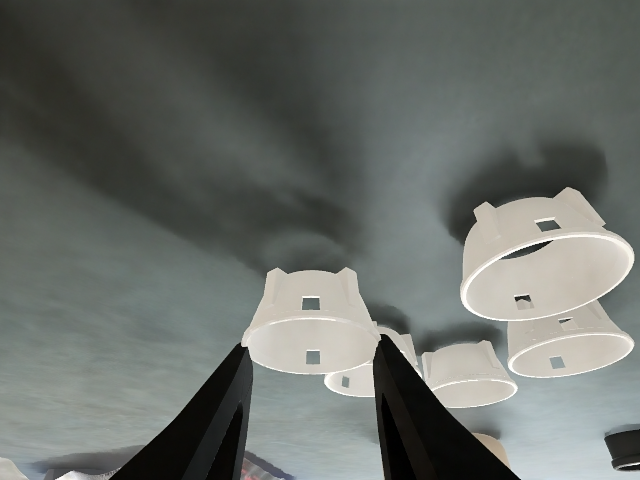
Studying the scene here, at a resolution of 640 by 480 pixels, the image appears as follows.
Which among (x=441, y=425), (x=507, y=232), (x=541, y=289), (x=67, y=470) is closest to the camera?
(x=441, y=425)

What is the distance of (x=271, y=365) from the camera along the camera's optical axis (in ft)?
0.355

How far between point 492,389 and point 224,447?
130 mm

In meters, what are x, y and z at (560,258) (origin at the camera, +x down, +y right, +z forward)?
(0.005, 0.069, 0.101)

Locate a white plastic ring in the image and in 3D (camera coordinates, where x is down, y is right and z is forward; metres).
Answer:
[273, 335], at (0.030, -0.015, 0.111)

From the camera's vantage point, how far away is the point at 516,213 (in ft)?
0.280

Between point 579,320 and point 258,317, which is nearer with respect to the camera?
point 258,317

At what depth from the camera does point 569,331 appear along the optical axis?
0.111 m

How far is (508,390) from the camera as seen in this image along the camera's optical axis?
0.155m

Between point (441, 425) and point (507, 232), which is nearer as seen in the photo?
point (441, 425)

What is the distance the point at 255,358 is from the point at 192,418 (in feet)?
0.118

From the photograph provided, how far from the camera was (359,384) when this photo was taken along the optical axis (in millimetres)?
157

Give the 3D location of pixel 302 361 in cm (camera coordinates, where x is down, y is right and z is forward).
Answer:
(3.9, -0.6, 11.3)

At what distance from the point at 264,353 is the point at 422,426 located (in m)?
0.057

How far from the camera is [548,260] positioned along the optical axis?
0.341 feet

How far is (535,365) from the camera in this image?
0.139m

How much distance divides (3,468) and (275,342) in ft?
1.170

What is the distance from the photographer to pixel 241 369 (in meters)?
0.090
